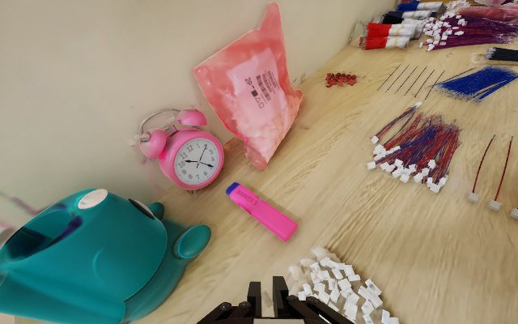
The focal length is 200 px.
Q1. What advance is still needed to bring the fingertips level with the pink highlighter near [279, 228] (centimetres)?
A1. About 9.4 cm

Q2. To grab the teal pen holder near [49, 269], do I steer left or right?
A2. Left

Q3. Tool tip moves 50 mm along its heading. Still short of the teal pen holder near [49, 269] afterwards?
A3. No

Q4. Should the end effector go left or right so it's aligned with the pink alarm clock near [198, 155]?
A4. Left

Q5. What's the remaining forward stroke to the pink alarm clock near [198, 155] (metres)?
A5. About 0.130 m

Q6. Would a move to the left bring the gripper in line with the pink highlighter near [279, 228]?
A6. No

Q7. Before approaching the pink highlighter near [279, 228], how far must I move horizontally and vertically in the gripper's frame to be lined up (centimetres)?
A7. Right: 1.9 cm / up: 2.2 cm

